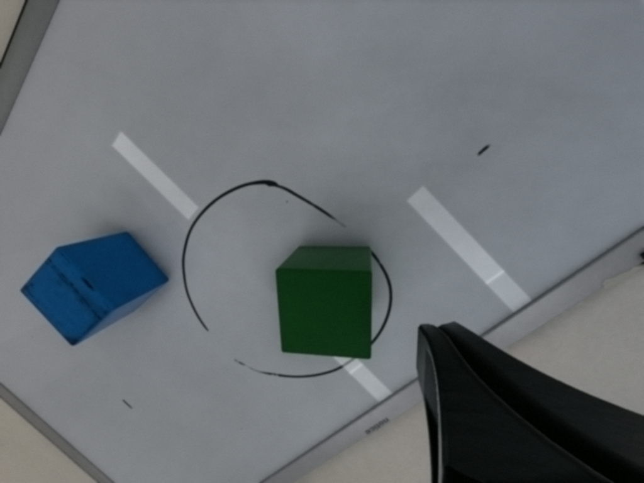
Along the viewing direction, how far away is the blue cube at pixel (x=118, y=270)? Reply in plain English.
=> Looks like 17.1 cm.
Along the viewing direction, how far away is the green cube at pixel (x=319, y=320)? Reply in plain English.
=> Looks like 13.4 cm.
Along the viewing direction, how far away is the point at (x=478, y=219)? Reply in plain English.
=> Looks like 15.6 cm.
Along the viewing direction, how far away is the point at (x=206, y=396)? Reply in plain English.
=> Looks like 22.4 cm.
Along the viewing direction, how far away is the point at (x=248, y=132)? Reply in plain English.
=> Looks like 16.7 cm.
Along the viewing direction, how far away is the point at (x=2, y=207)? Reply in plain English.
=> Looks like 21.3 cm.
i need the depth for the point at (x=396, y=96)
Reply in plain English.
=> About 14.8 cm from the camera.
